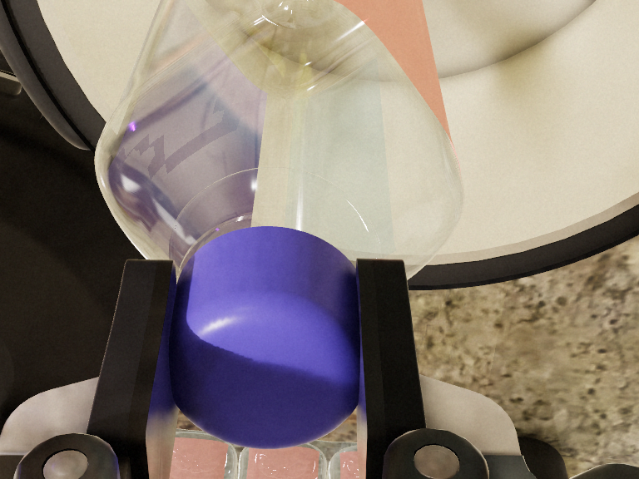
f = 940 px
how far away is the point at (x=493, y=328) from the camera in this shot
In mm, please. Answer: 584
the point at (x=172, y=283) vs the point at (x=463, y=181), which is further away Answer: point at (x=463, y=181)
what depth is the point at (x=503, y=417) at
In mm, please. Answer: 121
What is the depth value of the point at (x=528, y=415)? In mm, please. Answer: 630
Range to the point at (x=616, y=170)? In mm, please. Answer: 328
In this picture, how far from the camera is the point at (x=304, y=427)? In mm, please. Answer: 141
